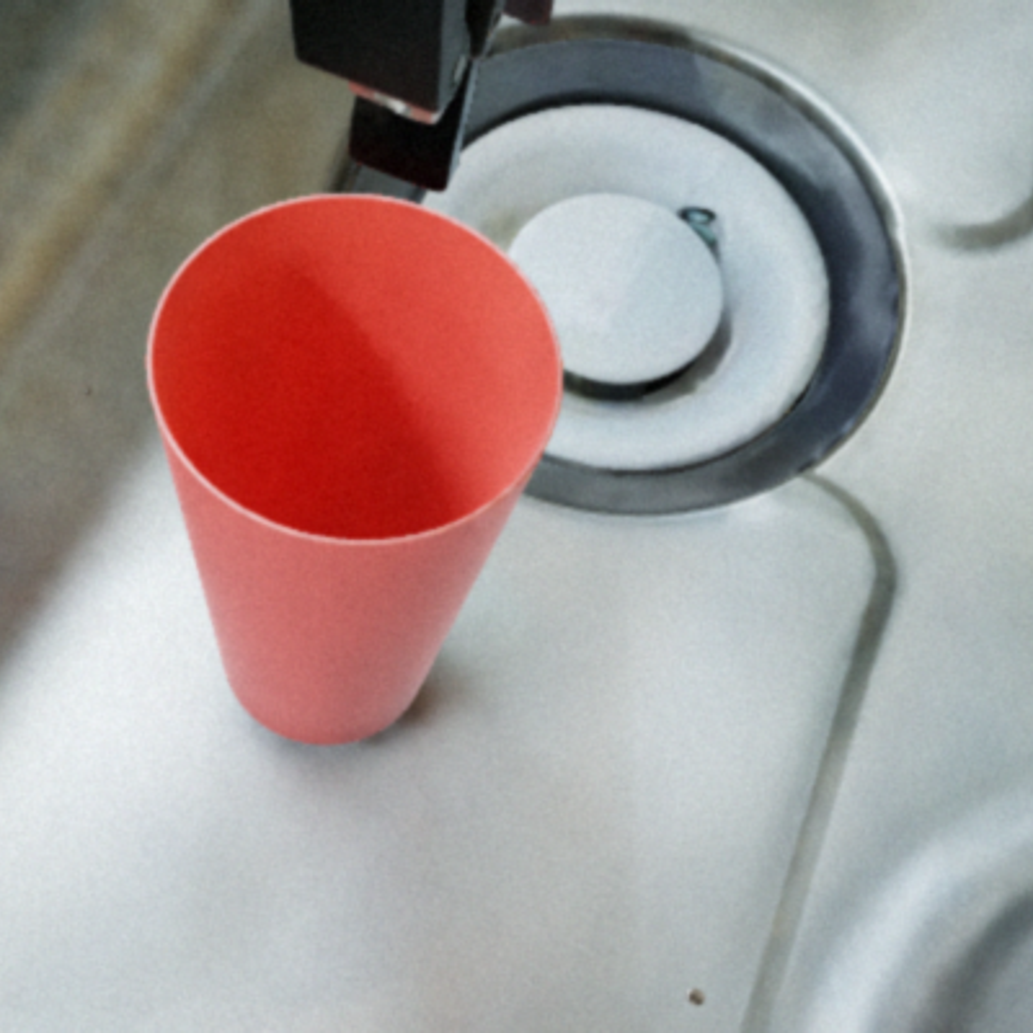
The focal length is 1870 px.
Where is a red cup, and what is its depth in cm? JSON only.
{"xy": [401, 453], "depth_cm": 49.3}
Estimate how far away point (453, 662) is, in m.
0.54
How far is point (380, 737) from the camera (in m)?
0.53
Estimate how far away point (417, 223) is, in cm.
42.3
